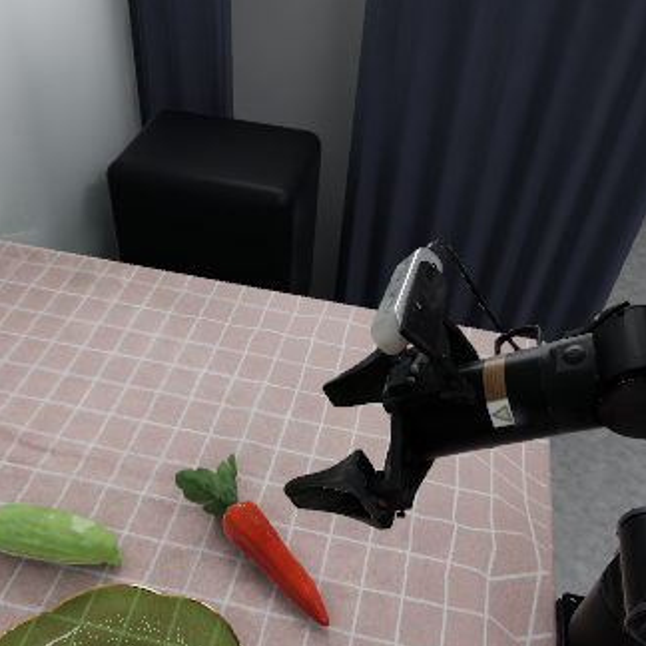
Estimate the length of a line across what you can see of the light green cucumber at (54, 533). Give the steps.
Real span ≈ 4.8 cm
Endpoints: (50, 562), (58, 508)
Span in pixels = √((58 − 50)² + (562 − 508)²) = 55 px
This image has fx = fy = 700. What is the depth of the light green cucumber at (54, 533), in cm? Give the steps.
Distance from the camera = focal length × real span ÷ span in pixels = 700 × 4.8 ÷ 55 = 61.1 cm
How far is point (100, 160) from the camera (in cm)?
131.3
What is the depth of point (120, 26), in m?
1.288
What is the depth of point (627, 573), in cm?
53.6
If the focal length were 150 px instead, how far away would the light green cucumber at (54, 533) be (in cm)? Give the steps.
Distance from the camera = focal length × real span ÷ span in pixels = 150 × 4.8 ÷ 55 = 13.1 cm
